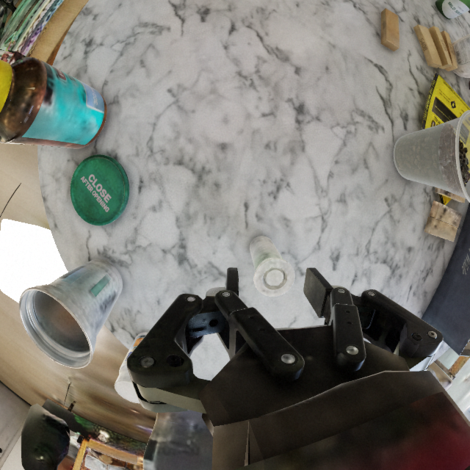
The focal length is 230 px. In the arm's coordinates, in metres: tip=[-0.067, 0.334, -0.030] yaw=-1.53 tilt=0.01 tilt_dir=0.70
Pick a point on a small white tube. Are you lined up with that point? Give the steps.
Small white tube: at (261, 250)
Spot straight below the gripper: (267, 269)
Gap right in the picture ≈ 0.000 m
Gap up in the picture ≈ 0.005 m
Picture right, in the arm's axes = (cos(yaw), sin(yaw)) = (cos(-1.53), sin(-1.53)) = (0.041, -0.999)
Picture up, in the arm's axes = (-sin(yaw), cos(yaw)) = (0.999, 0.041)
Move = gap right * picture right + gap up * picture up = 0.000 * (0.041, -0.999) + 0.005 * (0.999, 0.041) = (0.005, 0.000) m
Target = tip + move = (-0.067, 0.334) + (0.005, 0.000) = (-0.062, 0.334) m
Length of the move = sqrt(0.005^2 + 0.000^2) = 0.005 m
Lined up (within 0.02 m)? 0.005 < 0.02, so yes
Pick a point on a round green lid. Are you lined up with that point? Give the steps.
Round green lid: at (88, 190)
Spot straight below the gripper: (267, 269)
Gap right in the picture ≈ -0.207 m
Gap up in the picture ≈ 0.061 m
Picture right, in the arm's axes = (cos(yaw), sin(yaw)) = (cos(-1.53), sin(-1.53)) = (0.041, -0.999)
Picture up, in the arm's axes = (-sin(yaw), cos(yaw)) = (0.999, 0.041)
Move = gap right * picture right + gap up * picture up = -0.207 * (0.041, -0.999) + 0.061 * (0.999, 0.041) = (0.052, 0.209) m
Target = tip + move = (-0.067, 0.334) + (0.052, 0.209) = (-0.015, 0.543) m
Length of the move = sqrt(0.052^2 + 0.209^2) = 0.215 m
Lined up (within 0.02 m)? 0.215 >= 0.02, so no
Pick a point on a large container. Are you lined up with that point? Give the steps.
Large container: at (56, 110)
Spot straight below the gripper: (267, 269)
Gap right in the picture ≈ -0.185 m
Gap up in the picture ≈ 0.140 m
Picture right, in the arm's axes = (cos(yaw), sin(yaw)) = (cos(-1.53), sin(-1.53)) = (0.041, -0.999)
Picture up, in the arm's axes = (-sin(yaw), cos(yaw)) = (0.999, 0.041)
Move = gap right * picture right + gap up * picture up = -0.185 * (0.041, -0.999) + 0.140 * (0.999, 0.041) = (0.132, 0.191) m
Target = tip + move = (-0.067, 0.334) + (0.132, 0.191) = (0.065, 0.525) m
Length of the move = sqrt(0.132^2 + 0.191^2) = 0.232 m
Lined up (within 0.02 m)? 0.232 >= 0.02, so no
